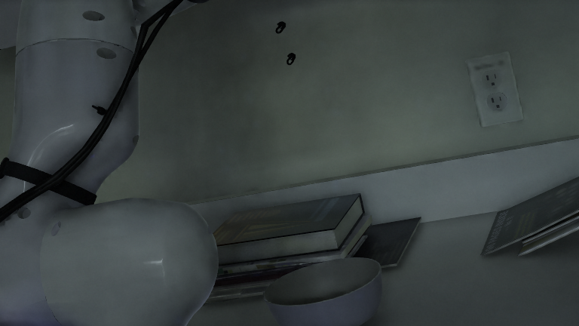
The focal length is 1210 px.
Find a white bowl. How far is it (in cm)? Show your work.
Location: (333, 292)
Edges: (263, 291), (382, 291)
Size in the image = 382 - 263 = 119 px
Physical size: about 17.5 cm
Distance from the camera = focal length * physical size / size in the image = 1210 * 17.5 / 119 = 177.9 cm
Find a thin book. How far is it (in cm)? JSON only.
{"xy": [353, 235], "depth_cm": 197.8}
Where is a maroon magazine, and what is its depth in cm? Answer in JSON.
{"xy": [252, 279], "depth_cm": 193.3}
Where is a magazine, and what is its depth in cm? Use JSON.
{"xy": [263, 284], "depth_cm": 191.0}
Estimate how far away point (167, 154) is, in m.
2.210
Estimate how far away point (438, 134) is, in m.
2.048
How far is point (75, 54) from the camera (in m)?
1.049
